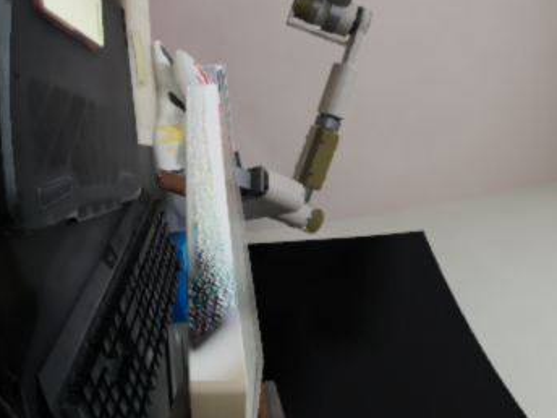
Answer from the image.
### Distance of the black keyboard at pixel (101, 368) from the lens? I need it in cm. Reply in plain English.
The camera is separated from the black keyboard at pixel (101, 368) by 37.7 centimeters.

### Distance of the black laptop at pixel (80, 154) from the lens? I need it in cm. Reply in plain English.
The camera is separated from the black laptop at pixel (80, 154) by 40.1 centimeters.

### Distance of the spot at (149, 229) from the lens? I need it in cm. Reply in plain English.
The camera is separated from the spot at (149, 229) by 60.6 centimeters.

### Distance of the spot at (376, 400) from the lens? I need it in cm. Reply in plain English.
The camera is separated from the spot at (376, 400) by 64.7 centimeters.

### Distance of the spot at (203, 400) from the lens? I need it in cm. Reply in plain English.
The camera is separated from the spot at (203, 400) by 11.9 centimeters.

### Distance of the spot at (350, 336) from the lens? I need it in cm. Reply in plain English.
The camera is separated from the spot at (350, 336) by 77.5 centimeters.

